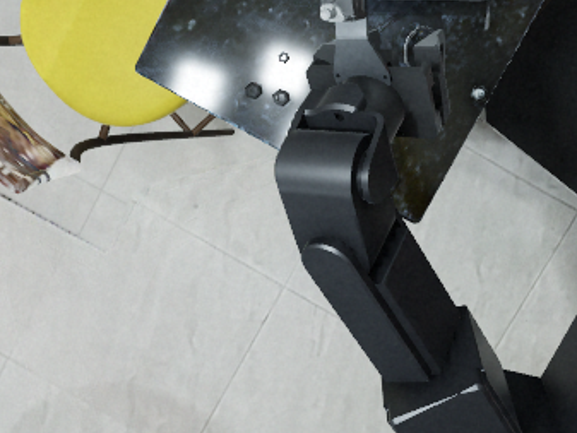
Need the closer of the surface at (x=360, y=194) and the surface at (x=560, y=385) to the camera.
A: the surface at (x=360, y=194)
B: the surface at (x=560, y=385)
A
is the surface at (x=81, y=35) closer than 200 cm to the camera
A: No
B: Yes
B
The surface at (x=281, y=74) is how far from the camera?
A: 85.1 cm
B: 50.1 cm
A
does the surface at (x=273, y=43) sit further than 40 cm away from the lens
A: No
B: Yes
B
